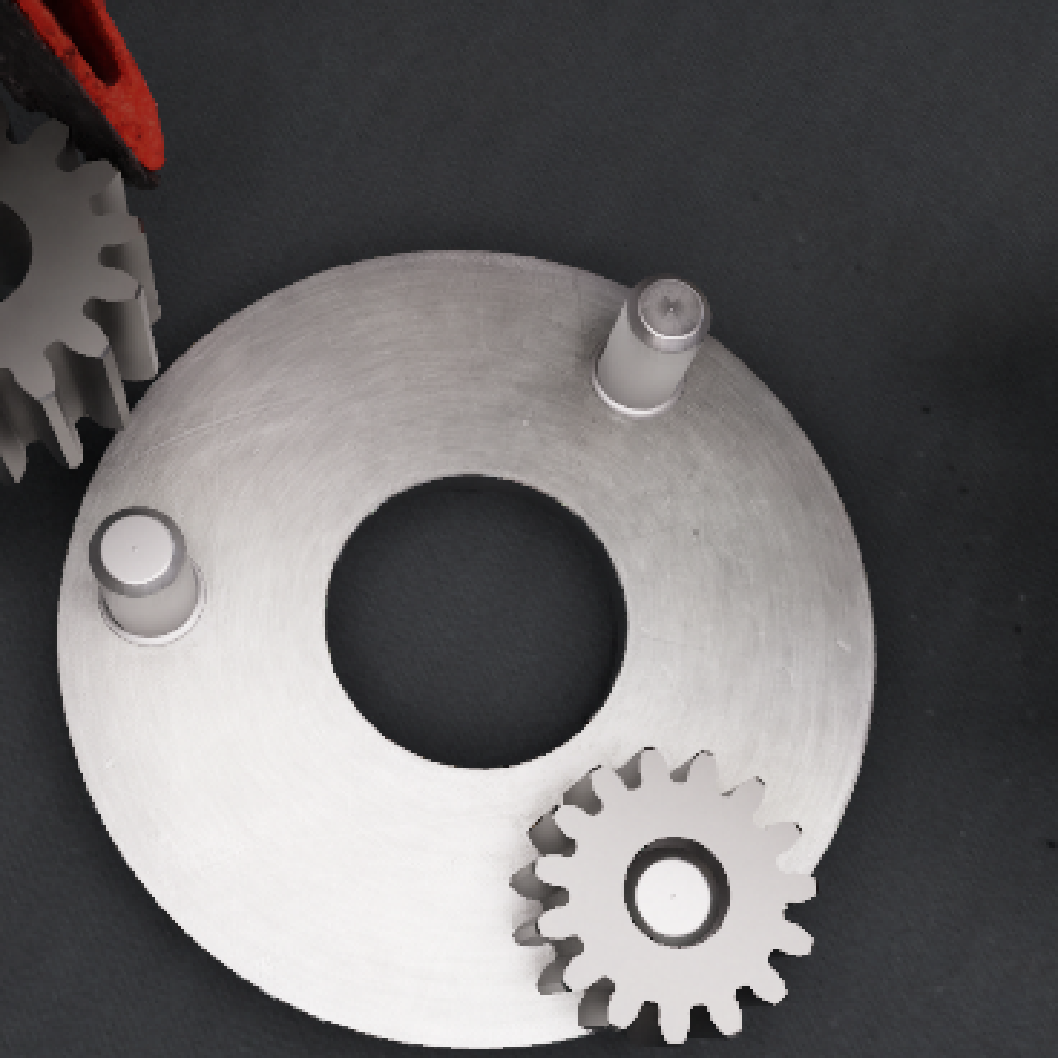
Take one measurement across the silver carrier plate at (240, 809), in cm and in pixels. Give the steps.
Physical span ≈ 13.6 cm
Edges: (135, 874), (783, 405)
Apparent span = √((783 − 135)² + (874 − 405)²) = 800 px
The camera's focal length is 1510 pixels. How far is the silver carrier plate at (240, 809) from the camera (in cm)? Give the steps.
Distance = focal length × physical span / apparent span = 1510 × 13.6 / 800 = 25.7 cm
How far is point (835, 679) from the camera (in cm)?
25.5
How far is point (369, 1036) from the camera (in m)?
0.238
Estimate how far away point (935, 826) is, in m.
0.257
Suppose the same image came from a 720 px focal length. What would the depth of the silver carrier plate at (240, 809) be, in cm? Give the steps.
Distance = focal length × physical span / apparent span = 720 × 13.6 / 800 = 12.2 cm
